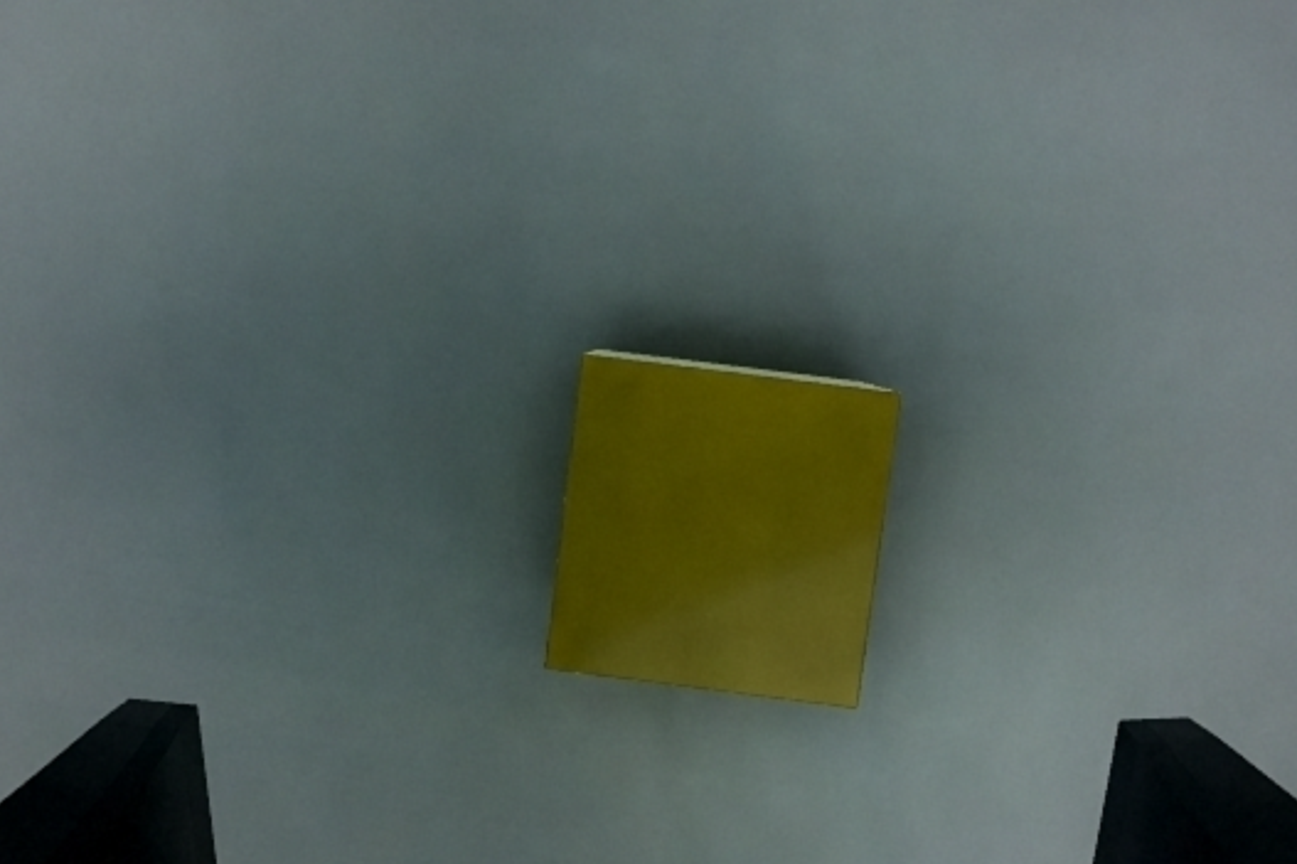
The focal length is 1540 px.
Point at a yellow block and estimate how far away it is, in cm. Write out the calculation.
Location: (749, 592)
Opposite edges: (701, 688), (742, 366)
Size in pixels = sqrt((742 - 701)^2 + (688 - 366)^2) = 325 px
Actual size: about 4.1 cm
Depth = focal length * actual size / size in pixels = 1540 * 4.1 / 325 = 19.4 cm
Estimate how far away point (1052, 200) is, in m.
0.226
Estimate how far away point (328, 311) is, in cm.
23.1
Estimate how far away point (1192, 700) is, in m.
0.232
